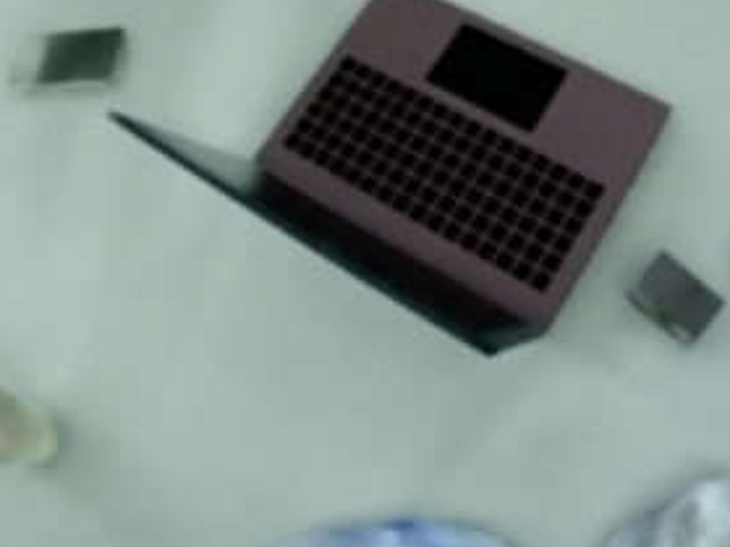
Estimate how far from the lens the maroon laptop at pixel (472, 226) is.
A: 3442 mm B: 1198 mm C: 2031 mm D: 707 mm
D
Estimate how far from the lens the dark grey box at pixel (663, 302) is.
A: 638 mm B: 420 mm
A
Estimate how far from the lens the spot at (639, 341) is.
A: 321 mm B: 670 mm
B
